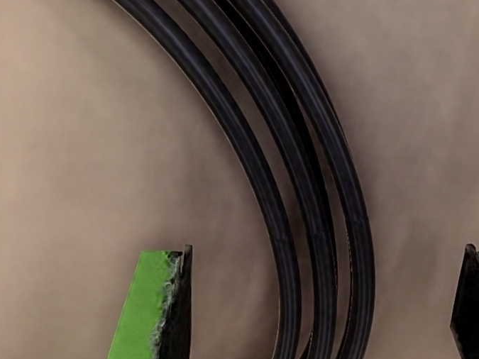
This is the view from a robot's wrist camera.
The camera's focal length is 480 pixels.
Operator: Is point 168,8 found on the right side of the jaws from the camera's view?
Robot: no
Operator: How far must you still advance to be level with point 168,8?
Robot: Close to 26 millimetres.
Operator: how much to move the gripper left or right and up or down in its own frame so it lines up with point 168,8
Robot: It's 32 millimetres left and 50 millimetres up in the gripper's frame.
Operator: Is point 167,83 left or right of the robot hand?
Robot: Left, I think.
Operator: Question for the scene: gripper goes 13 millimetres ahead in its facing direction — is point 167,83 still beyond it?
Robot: yes
